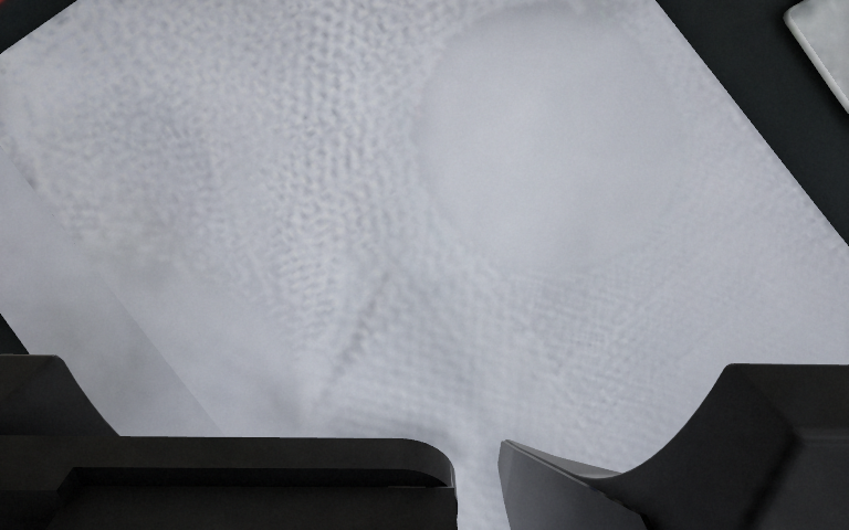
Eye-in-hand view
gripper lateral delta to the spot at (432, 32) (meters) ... right by 0.011
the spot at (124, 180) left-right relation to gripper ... left
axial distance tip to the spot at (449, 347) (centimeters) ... 2.6
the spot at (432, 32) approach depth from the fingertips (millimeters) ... 84
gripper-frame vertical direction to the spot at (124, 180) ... up
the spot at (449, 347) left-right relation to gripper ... right
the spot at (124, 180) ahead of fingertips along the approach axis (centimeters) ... 5.6
